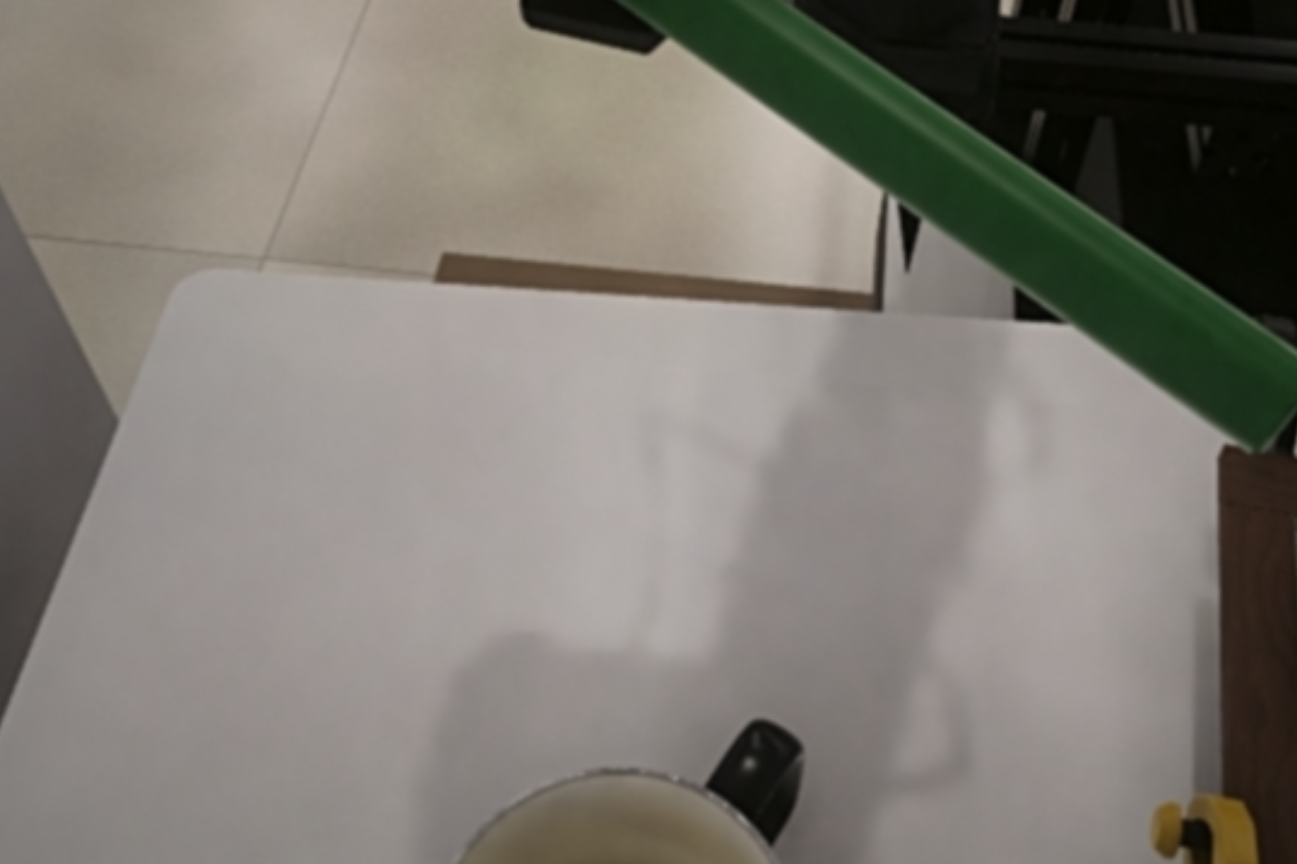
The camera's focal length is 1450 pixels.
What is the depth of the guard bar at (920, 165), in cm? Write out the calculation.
Physical span ≈ 1.2 cm
Edges: (896, 199), (954, 118)
Span in pixels = sqrt((954 - 896)^2 + (199 - 118)^2) = 100 px
Depth = focal length * physical span / span in pixels = 1450 * 1.2 / 100 = 17.4 cm
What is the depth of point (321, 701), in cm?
43.8
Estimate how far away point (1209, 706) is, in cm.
44.8
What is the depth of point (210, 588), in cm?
46.0
